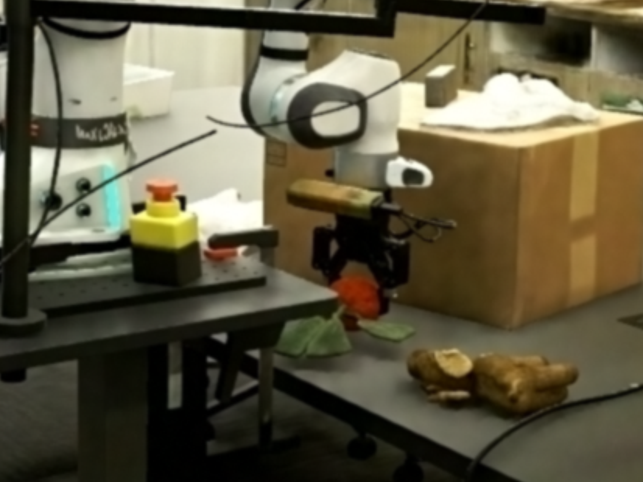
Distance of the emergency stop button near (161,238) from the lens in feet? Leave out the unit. 6.8
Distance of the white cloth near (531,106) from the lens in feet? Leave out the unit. 8.4
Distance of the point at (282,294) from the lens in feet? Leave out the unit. 6.9
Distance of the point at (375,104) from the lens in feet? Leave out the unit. 7.6
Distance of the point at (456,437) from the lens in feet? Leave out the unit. 6.8
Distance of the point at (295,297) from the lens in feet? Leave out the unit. 6.8
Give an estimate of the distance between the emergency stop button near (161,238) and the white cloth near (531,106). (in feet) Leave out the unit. 2.4
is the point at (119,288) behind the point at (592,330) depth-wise No
